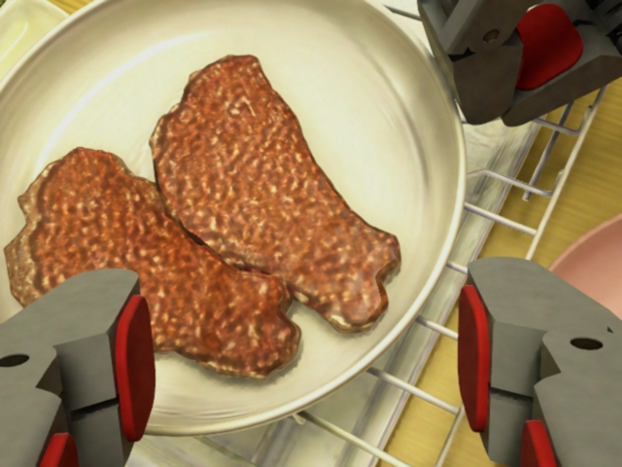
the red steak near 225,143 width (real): 0.057 m
